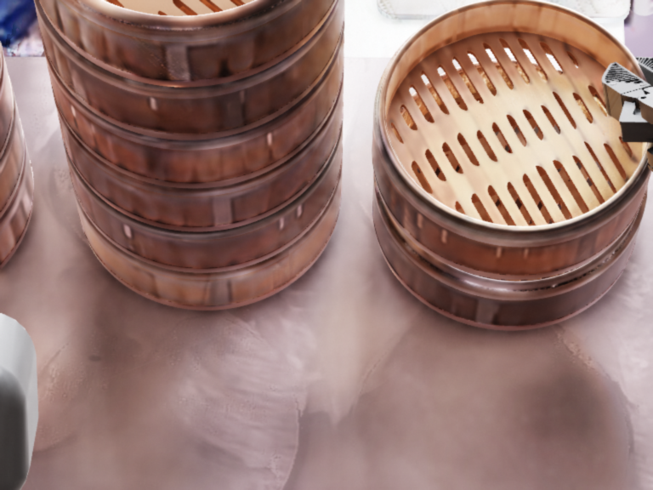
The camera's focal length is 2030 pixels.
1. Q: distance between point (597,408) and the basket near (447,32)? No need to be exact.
Around 1 foot
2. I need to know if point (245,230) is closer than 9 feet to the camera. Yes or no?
Yes
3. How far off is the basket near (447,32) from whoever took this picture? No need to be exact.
Around 5 feet
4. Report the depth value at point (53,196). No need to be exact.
Around 5 feet
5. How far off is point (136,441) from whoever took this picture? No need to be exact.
Around 5 feet
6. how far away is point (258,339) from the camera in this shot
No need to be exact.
Around 5 feet
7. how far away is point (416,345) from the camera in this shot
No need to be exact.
Around 5 feet
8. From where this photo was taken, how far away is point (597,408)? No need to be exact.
Around 5 feet
